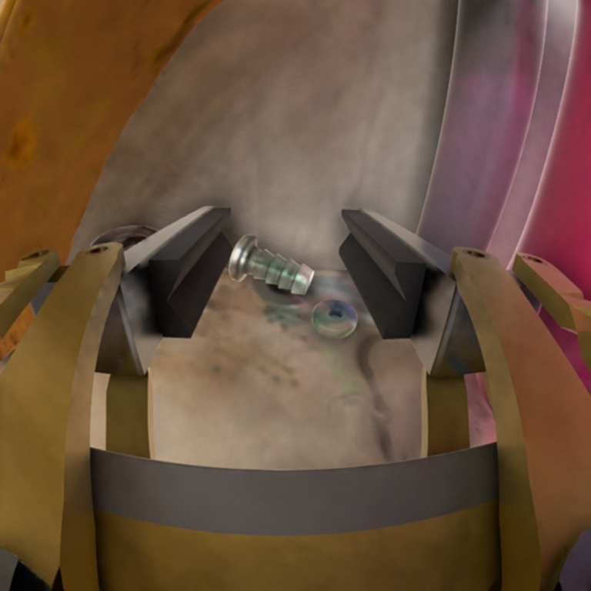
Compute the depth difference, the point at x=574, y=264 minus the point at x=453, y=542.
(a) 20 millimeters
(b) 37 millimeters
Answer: (b) 37 millimeters
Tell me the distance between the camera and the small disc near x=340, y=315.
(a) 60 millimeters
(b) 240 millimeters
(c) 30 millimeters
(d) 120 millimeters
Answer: (d) 120 millimeters
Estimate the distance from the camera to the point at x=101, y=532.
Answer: 12 millimeters.
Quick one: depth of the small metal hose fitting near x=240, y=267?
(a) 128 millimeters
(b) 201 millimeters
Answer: (a) 128 millimeters
